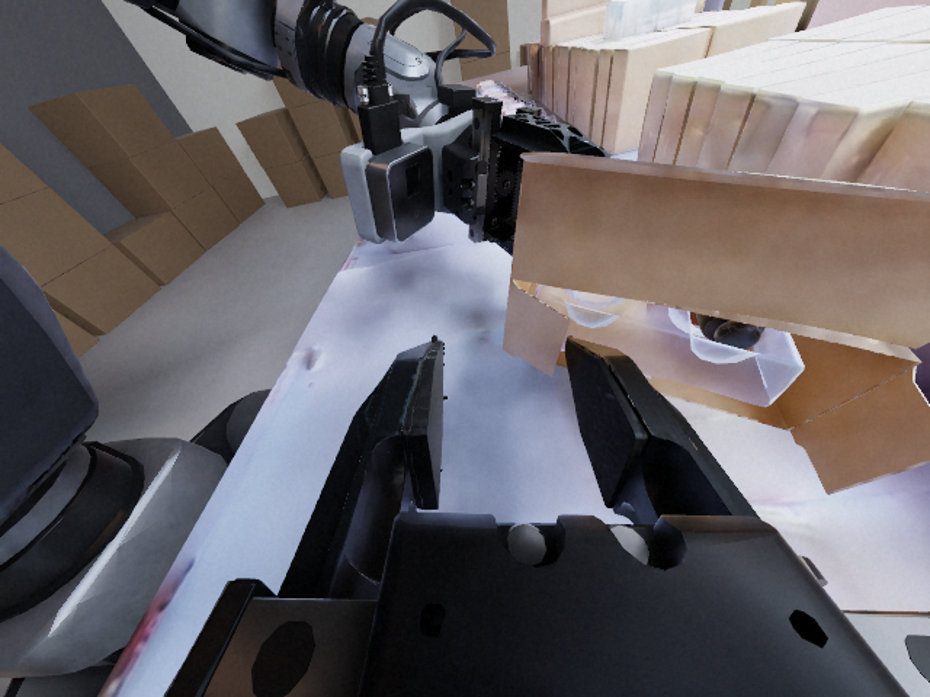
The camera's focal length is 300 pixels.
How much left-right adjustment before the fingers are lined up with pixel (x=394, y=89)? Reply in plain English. The side offset from the fingertips to pixel (x=394, y=89) works out to 6.9cm to the left.
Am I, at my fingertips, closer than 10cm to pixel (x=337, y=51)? no
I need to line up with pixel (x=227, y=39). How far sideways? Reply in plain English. The horizontal offset in the image from the tool tip to pixel (x=227, y=39) is 19.3cm to the left.
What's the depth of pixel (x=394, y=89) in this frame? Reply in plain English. The z-distance from the camera to pixel (x=394, y=89) is 22.0cm.
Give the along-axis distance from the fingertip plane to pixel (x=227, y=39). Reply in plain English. The gripper's remaining advance to be level with pixel (x=227, y=39) is 21.7cm.
